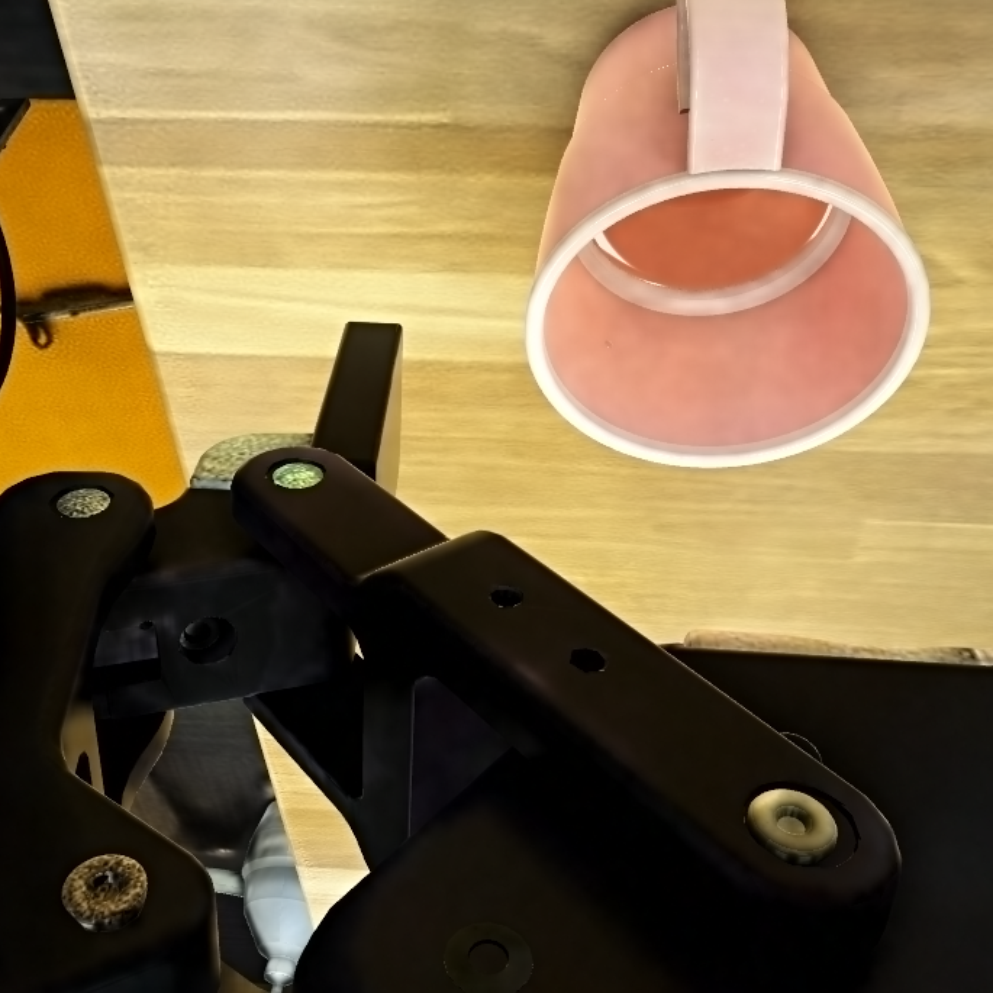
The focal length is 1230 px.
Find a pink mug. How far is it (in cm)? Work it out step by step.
Position in the image: (741, 308)
Endpoints: (599, 56), (795, 453)
Apparent size = √((795 - 599)² + (453 - 56)²) = 443 px
Physical size ≈ 8.0 cm
Depth = focal length × physical size / apparent size = 1230 × 8.0 / 443 = 22.2 cm
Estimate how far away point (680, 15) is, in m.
0.188
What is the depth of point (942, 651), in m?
0.100
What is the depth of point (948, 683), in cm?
9.5
